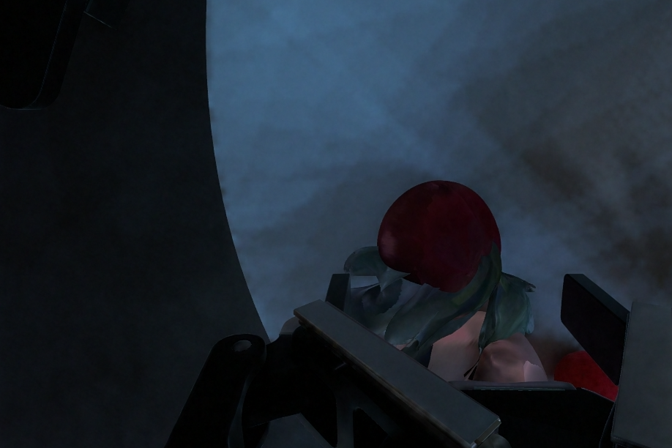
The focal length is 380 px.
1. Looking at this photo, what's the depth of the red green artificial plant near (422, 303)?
19.9 cm from the camera.
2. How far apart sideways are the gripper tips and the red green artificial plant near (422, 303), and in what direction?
Should be 0.8 cm left.
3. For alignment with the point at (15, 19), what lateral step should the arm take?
About 26.5 cm left, I think.
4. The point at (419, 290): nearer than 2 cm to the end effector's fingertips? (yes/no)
no
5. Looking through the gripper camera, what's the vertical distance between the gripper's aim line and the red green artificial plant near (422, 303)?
About 2.7 cm down.
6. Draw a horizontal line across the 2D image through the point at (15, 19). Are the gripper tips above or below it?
In the 2D image, the gripper tips are below the point at (15, 19).
